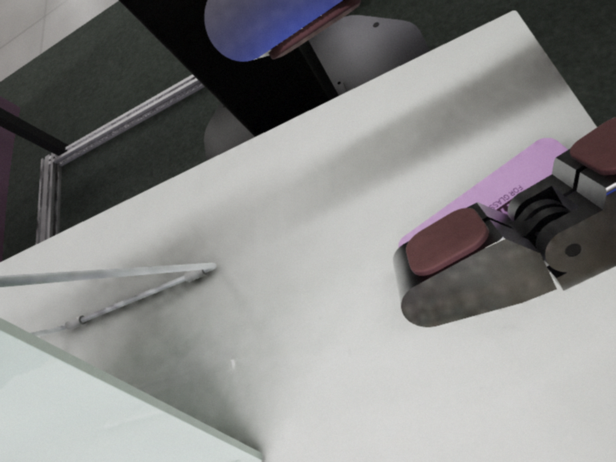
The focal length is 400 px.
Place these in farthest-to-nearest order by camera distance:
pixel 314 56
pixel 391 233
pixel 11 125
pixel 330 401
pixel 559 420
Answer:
pixel 11 125, pixel 314 56, pixel 391 233, pixel 330 401, pixel 559 420

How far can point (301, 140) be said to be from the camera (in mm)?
338

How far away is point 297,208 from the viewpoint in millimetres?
317

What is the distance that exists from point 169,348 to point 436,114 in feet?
0.911

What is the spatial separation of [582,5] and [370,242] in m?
1.039

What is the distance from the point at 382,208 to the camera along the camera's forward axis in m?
0.288

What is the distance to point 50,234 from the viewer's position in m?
1.429

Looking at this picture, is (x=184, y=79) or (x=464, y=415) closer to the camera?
(x=464, y=415)

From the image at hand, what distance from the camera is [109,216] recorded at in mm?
408

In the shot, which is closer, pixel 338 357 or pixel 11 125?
pixel 338 357

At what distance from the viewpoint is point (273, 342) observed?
0.288m

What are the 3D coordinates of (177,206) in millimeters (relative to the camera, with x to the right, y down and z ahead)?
(-122, -23, 373)

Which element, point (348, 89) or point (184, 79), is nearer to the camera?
point (348, 89)

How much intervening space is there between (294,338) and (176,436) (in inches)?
3.76

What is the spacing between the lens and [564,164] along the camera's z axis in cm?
14.7

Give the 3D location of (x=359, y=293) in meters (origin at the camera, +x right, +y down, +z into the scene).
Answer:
(0.036, 0.043, 0.274)

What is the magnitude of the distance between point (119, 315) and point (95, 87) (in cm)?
166.7

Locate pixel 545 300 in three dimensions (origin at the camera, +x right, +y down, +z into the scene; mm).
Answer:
(136, 40, 228)

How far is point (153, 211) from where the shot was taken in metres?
0.384

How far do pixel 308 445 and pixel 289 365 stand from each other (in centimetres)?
5.1

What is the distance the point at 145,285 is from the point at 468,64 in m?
0.322

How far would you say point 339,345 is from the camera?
0.268 meters

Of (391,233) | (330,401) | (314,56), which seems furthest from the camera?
(314,56)
